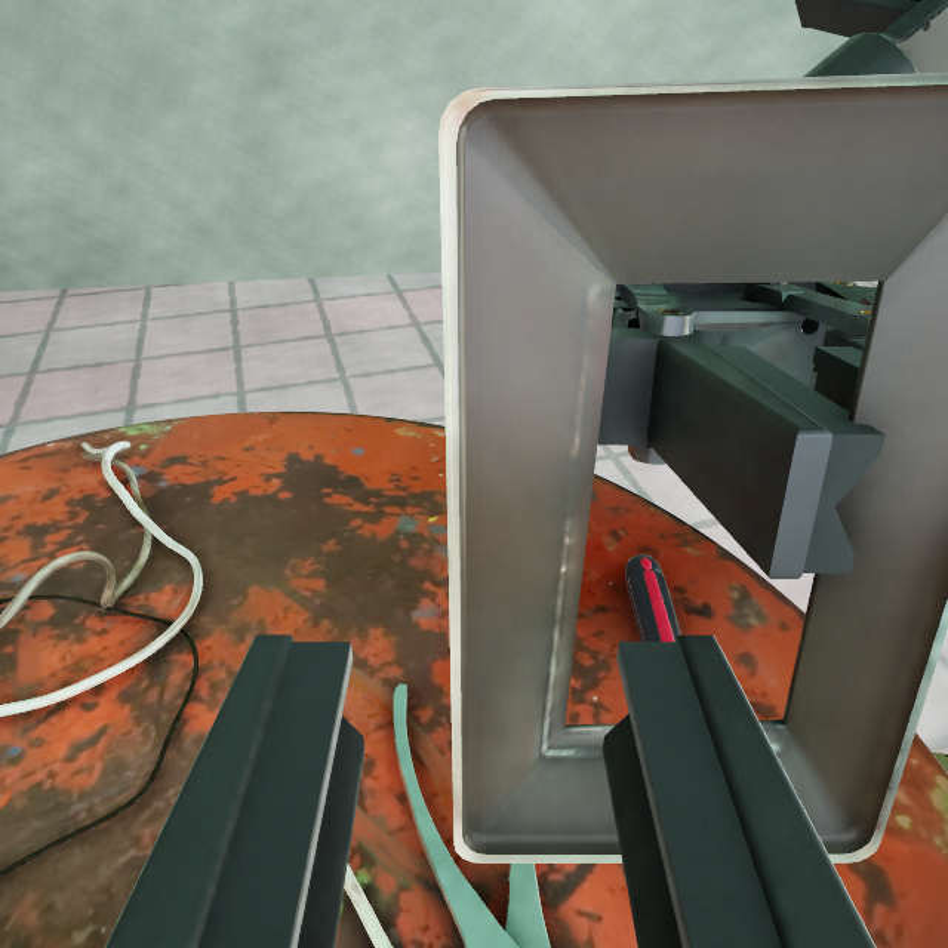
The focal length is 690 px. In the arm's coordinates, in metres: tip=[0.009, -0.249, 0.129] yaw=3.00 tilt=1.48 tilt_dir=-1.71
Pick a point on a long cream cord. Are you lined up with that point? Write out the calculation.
Long cream cord: pixel (31, 705)
Going straight down, the gripper lands at: (479, 860)
Offset right in the image ~ -0.206 m
Offset up in the image ~ 0.135 m
Image right, in the arm's axes = (cos(yaw), sin(yaw)) = (cos(3.00), sin(3.00)) = (-0.990, 0.141)
Image up, in the arm's axes = (-sin(yaw), cos(yaw)) = (-0.141, -0.990)
Move = offset right * image right + offset up * image up = -0.206 * (-0.990, 0.141) + 0.135 * (-0.141, -0.990) = (0.185, -0.163) m
Goal = tip + move = (0.009, -0.249) + (0.185, -0.163) = (0.194, -0.412) m
Length of the move = sqrt(0.185**2 + (-0.163)**2) = 0.247 m
Lined up (within 0.02 m)? 0.247 >= 0.02, so no
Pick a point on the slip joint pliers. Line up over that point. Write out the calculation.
Slip joint pliers: pixel (520, 893)
Going straight down, the gripper lands at: (479, 860)
Offset right in the image ~ 0.018 m
Offset up in the image ~ 0.056 m (measured parallel to the ground, though from here the point appears below the landing spot)
Image right, in the arm's axes = (cos(yaw), sin(yaw)) = (cos(3.00), sin(3.00)) = (-0.990, 0.141)
Image up, in the arm's axes = (-sin(yaw), cos(yaw)) = (-0.141, -0.990)
Move = offset right * image right + offset up * image up = 0.018 * (-0.990, 0.141) + 0.056 * (-0.141, -0.990) = (-0.026, -0.053) m
Goal = tip + move = (0.009, -0.249) + (-0.026, -0.053) = (-0.017, -0.302) m
Length of the move = sqrt((-0.026)**2 + (-0.053)**2) = 0.059 m
Already lined up (within 0.02 m)? 0.059 >= 0.02, so no
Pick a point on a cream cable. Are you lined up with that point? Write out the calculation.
Cream cable: pixel (369, 923)
Going straight down, the gripper lands at: (479, 860)
Offset right in the image ~ -0.038 m
Offset up in the image ~ 0.046 m (measured parallel to the ground, though from here the point appears below the landing spot)
Image right, in the arm's axes = (cos(yaw), sin(yaw)) = (cos(3.00), sin(3.00)) = (-0.990, 0.141)
Image up, in the arm's axes = (-sin(yaw), cos(yaw)) = (-0.141, -0.990)
Move = offset right * image right + offset up * image up = -0.038 * (-0.990, 0.141) + 0.046 * (-0.141, -0.990) = (0.031, -0.051) m
Goal = tip + move = (0.009, -0.249) + (0.031, -0.051) = (0.040, -0.300) m
Length of the move = sqrt(0.031**2 + (-0.051)**2) = 0.060 m
Lined up (within 0.02 m)? 0.060 >= 0.02, so no
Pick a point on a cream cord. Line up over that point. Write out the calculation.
Cream cord: pixel (18, 602)
Going straight down, the gripper lands at: (479, 860)
Offset right in the image ~ -0.232 m
Offset up in the image ~ 0.184 m
Image right, in the arm's axes = (cos(yaw), sin(yaw)) = (cos(3.00), sin(3.00)) = (-0.990, 0.141)
Image up, in the arm's axes = (-sin(yaw), cos(yaw)) = (-0.141, -0.990)
Move = offset right * image right + offset up * image up = -0.232 * (-0.990, 0.141) + 0.184 * (-0.141, -0.990) = (0.204, -0.215) m
Goal = tip + move = (0.009, -0.249) + (0.204, -0.215) = (0.213, -0.464) m
Length of the move = sqrt(0.204**2 + (-0.215)**2) = 0.296 m
Already lined up (within 0.02 m)? 0.296 >= 0.02, so no
